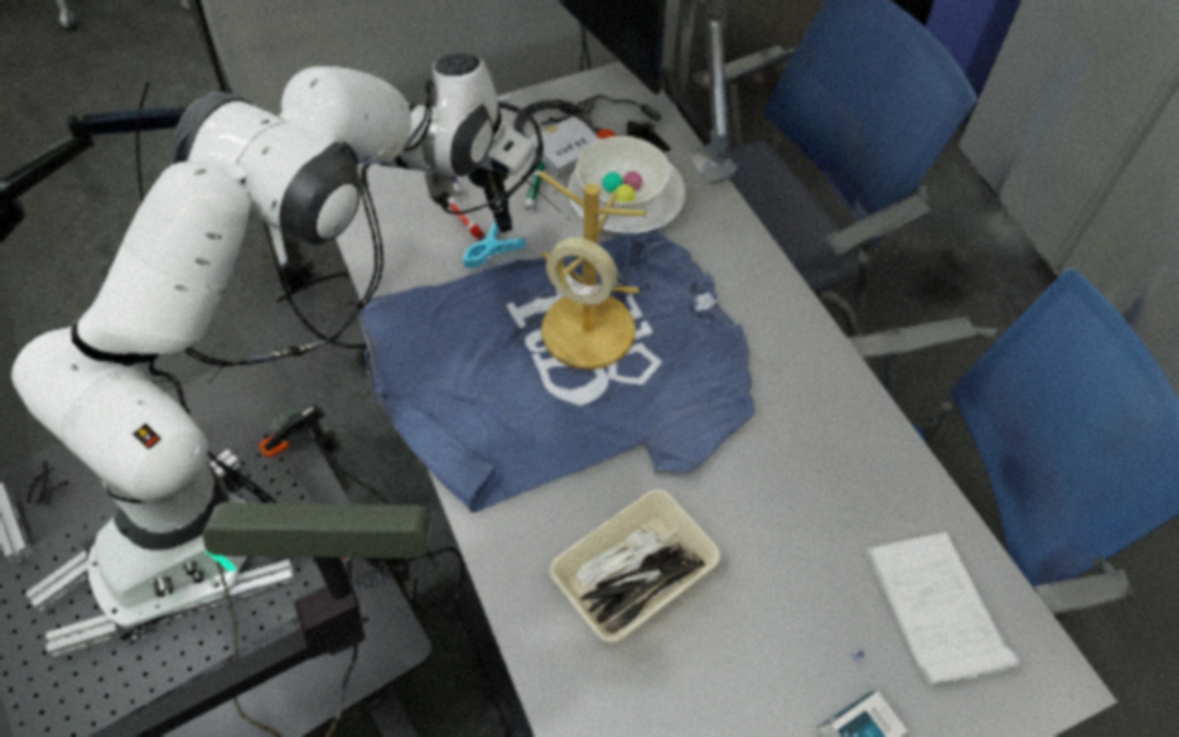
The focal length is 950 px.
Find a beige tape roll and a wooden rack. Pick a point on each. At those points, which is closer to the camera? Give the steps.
Beige tape roll: at (603, 269), depth: about 144.8 cm
Wooden rack: at (590, 325), depth: about 163.4 cm
Depths: 144.8 < 163.4
Answer: beige tape roll
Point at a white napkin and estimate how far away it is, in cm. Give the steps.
Position in the image: (945, 645)
Edge pixels: (911, 538), (974, 677)
Apparent span = sqrt((974 - 911)^2 + (677 - 538)^2) = 153 px
Actual span: about 21.5 cm
Distance = focal length * actual span / apparent span = 950 * 21.5 / 153 = 133.5 cm
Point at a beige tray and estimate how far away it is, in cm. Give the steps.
Position in the image: (640, 514)
Edge pixels: (576, 607), (692, 517)
Apparent span = sqrt((692 - 576)^2 + (607 - 517)^2) = 147 px
Actual span: about 22.0 cm
Distance = focal length * actual span / apparent span = 950 * 22.0 / 147 = 142.2 cm
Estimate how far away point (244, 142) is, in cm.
102.1
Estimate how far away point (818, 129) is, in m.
2.21
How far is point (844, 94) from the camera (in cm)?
212.7
